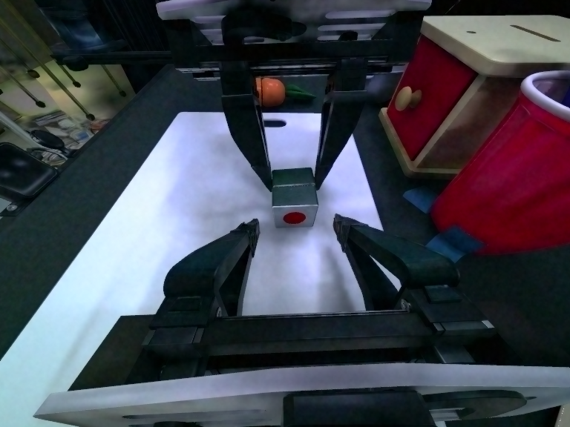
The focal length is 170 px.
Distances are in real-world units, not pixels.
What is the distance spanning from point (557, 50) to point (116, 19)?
0.782m

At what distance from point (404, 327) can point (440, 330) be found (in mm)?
10

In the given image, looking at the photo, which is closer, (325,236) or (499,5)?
(325,236)

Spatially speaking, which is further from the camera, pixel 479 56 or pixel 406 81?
pixel 406 81

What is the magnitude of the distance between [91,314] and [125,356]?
0.395ft

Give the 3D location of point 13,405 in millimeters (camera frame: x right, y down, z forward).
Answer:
(-161, 114, 103)

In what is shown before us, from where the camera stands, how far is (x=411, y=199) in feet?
0.630

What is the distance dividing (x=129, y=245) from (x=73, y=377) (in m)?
0.090

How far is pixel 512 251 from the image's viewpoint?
0.130 m

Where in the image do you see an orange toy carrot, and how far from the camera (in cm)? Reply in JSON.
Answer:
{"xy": [274, 90], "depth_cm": 28.0}

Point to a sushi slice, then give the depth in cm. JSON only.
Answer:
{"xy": [295, 204], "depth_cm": 13.7}

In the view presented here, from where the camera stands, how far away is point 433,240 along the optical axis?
165mm

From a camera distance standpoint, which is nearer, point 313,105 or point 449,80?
point 449,80

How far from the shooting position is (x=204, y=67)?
0.113 meters

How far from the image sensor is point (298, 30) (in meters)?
0.115

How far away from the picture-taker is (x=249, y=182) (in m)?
0.200

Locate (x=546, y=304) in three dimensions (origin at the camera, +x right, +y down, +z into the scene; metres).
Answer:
(0.201, 0.070, 0.134)

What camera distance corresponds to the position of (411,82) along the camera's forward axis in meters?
0.215

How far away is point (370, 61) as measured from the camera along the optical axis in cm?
11.1
